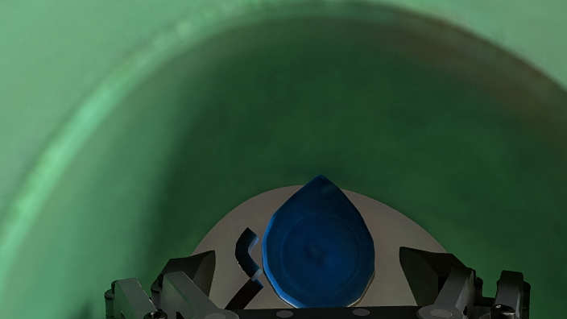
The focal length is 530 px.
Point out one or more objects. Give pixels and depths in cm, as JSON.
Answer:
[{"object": "blue teardrop-shaped gadget", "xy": [319, 227], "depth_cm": 23.3}]

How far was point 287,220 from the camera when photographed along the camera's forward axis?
0.234 metres

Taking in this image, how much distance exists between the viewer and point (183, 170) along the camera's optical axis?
0.192m

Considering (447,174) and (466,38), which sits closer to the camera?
(466,38)

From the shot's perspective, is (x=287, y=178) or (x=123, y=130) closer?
(x=123, y=130)

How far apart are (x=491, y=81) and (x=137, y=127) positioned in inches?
3.86

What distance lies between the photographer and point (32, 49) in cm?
13.4

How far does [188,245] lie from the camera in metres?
0.244

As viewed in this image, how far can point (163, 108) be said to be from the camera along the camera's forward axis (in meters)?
0.155

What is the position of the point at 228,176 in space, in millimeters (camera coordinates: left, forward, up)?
(23, 226, -7)

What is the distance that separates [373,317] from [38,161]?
0.090 meters

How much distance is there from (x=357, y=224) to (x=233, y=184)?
5.7 cm

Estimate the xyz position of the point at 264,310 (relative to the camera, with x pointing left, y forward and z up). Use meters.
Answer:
(0.005, 0.143, -0.040)

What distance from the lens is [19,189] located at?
0.123 m

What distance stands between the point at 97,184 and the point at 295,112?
2.98 inches

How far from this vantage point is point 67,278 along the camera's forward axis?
0.497 ft

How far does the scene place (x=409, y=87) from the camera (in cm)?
16.4
